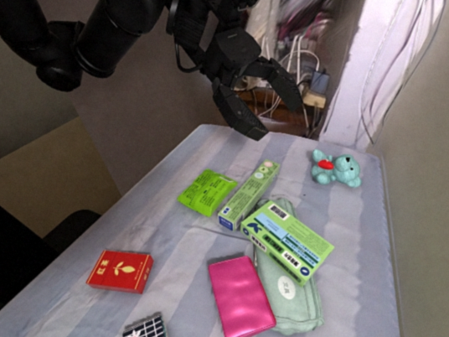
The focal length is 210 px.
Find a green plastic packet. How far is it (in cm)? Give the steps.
Position in the image: (210, 186)
Edges: (194, 180), (220, 202)
Size in the image = √((220 − 194)² + (202 − 180)²) = 34 px
Real size ≈ 7.6 cm
Distance = focal length × real size / size in the image = 210 × 7.6 / 34 = 46.9 cm
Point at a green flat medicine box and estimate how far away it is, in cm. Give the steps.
Position in the image: (270, 221)
Edges: (269, 258), (299, 222)
Size in the image = √((299 − 269)² + (258 − 222)²) = 47 px
Real size ≈ 7.7 cm
Distance = focal length × real size / size in the image = 210 × 7.7 / 47 = 34.4 cm
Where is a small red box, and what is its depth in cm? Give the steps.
Position in the image: (133, 274)
Edges: (93, 268), (148, 275)
Size in the image = √((148 − 93)² + (275 − 268)²) = 55 px
Real size ≈ 8.8 cm
Distance = focal length × real size / size in the image = 210 × 8.8 / 55 = 33.6 cm
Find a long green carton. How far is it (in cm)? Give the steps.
Position in the image: (271, 169)
Edges: (241, 187), (257, 200)
Size in the image = √((257 − 241)² + (200 − 187)²) = 21 px
Real size ≈ 4.5 cm
Distance = focal length × real size / size in the image = 210 × 4.5 / 21 = 45.0 cm
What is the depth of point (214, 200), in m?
0.425
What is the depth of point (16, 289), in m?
0.527
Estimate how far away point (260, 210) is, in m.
0.363
